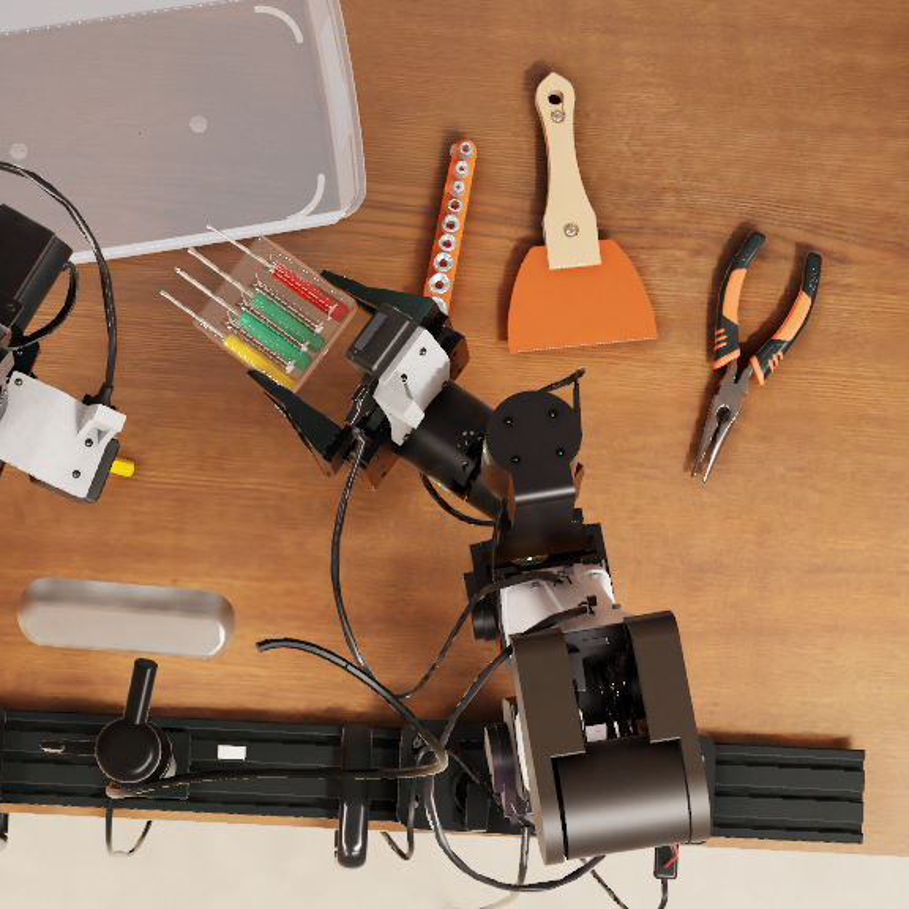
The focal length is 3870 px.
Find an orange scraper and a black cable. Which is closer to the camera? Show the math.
Orange scraper: pixel (573, 306), depth ≈ 251.4 cm
Black cable: pixel (299, 644), depth ≈ 159.1 cm
Compare the depths: 159.1 < 251.4
Answer: black cable
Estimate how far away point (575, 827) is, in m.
2.059
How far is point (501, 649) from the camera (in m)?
2.302
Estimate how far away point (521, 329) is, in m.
2.512
